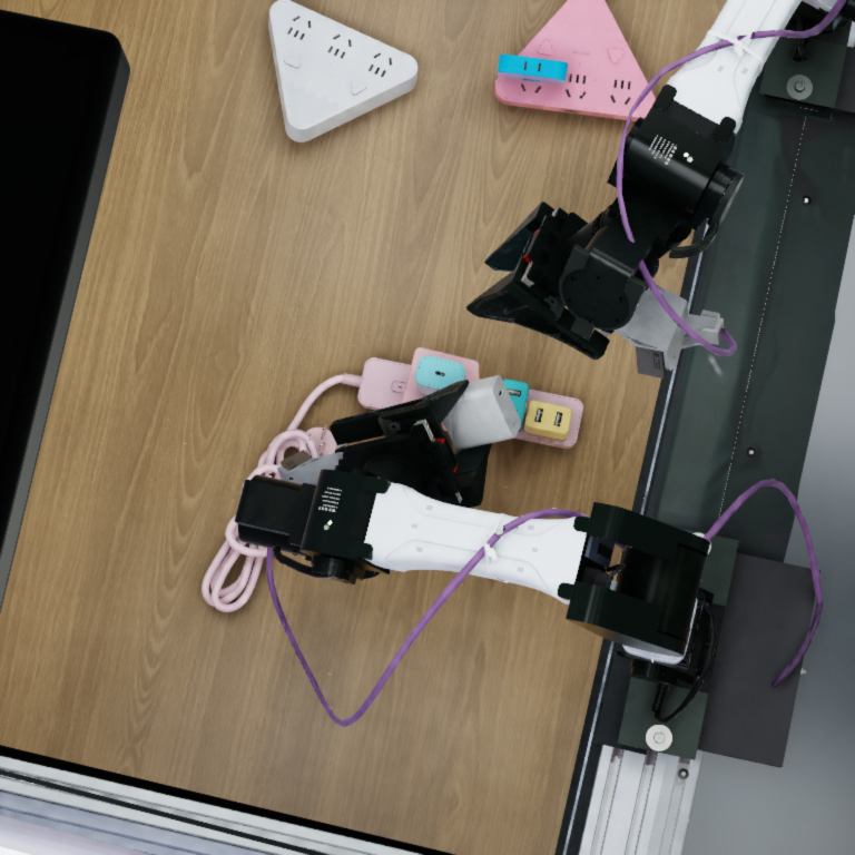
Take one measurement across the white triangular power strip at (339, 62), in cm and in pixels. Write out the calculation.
Real size ≈ 12.2 cm
Edge pixels: (276, 73), (405, 52)
Size in pixels = √((405 − 276)² + (73 − 52)²) = 131 px
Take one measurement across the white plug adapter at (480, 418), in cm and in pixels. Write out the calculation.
Real size ≈ 5.5 cm
Edge pixels: (472, 381), (487, 444)
Size in pixels = √((487 − 472)² + (444 − 381)²) = 65 px
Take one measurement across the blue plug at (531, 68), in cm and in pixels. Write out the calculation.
Real size ≈ 6.3 cm
Edge pixels: (497, 65), (566, 73)
Size in pixels = √((566 − 497)² + (73 − 65)²) = 69 px
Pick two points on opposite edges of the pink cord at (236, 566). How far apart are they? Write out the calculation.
Real size ≈ 4.3 cm
Edge pixels: (214, 557), (258, 576)
Size in pixels = √((258 − 214)² + (576 − 557)²) = 48 px
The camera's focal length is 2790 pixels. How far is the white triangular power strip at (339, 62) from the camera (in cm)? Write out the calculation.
Distance from the camera = focal length × real size ÷ size in pixels = 2790 × 12.2 ÷ 131 = 259.8 cm
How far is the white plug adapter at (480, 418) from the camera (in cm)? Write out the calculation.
Distance from the camera = focal length × real size ÷ size in pixels = 2790 × 5.5 ÷ 65 = 236.1 cm
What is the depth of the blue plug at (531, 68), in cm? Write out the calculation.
Distance from the camera = focal length × real size ÷ size in pixels = 2790 × 6.3 ÷ 69 = 254.7 cm
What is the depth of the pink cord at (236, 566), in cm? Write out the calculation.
Distance from the camera = focal length × real size ÷ size in pixels = 2790 × 4.3 ÷ 48 = 249.9 cm
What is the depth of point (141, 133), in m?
2.617
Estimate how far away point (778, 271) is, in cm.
258.0
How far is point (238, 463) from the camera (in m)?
2.566
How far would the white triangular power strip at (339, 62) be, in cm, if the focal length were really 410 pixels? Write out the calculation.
Distance from the camera = focal length × real size ÷ size in pixels = 410 × 12.2 ÷ 131 = 38.2 cm
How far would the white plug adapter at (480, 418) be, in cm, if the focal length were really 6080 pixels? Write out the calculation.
Distance from the camera = focal length × real size ÷ size in pixels = 6080 × 5.5 ÷ 65 = 514.5 cm
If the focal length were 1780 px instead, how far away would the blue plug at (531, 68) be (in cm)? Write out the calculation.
Distance from the camera = focal length × real size ÷ size in pixels = 1780 × 6.3 ÷ 69 = 162.5 cm
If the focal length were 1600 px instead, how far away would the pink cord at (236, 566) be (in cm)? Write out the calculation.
Distance from the camera = focal length × real size ÷ size in pixels = 1600 × 4.3 ÷ 48 = 143.3 cm
